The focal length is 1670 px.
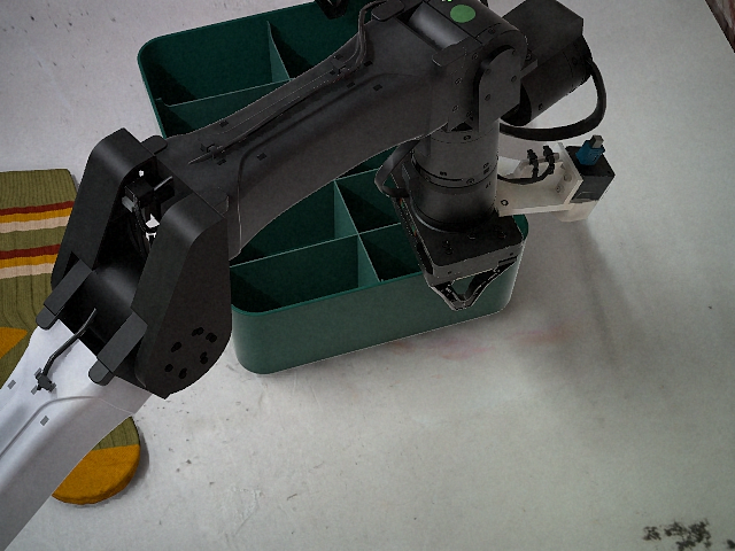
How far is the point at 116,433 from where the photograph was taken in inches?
47.44

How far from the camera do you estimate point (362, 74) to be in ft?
3.15

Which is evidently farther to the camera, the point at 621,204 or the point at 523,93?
the point at 621,204

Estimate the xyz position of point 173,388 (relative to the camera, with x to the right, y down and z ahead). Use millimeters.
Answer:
(-110, 64, 948)

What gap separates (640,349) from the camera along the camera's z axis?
49.74 inches

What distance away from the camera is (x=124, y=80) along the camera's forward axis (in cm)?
145.2

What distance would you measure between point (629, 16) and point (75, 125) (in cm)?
50.4

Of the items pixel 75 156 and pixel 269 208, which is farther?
pixel 75 156

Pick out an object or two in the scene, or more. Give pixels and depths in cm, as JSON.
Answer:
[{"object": "green sock", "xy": [123, 486], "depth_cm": 118.1}]

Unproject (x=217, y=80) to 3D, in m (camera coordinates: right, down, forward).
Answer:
(-0.127, -0.164, 1.409)

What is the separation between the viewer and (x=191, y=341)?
0.93 m

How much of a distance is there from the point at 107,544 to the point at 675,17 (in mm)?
710

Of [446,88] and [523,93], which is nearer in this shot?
[446,88]

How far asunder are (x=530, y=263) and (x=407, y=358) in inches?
5.35

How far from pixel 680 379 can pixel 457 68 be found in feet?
1.25

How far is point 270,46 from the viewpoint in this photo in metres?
1.40

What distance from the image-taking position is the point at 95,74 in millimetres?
1458

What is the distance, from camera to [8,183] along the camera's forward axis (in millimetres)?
1363
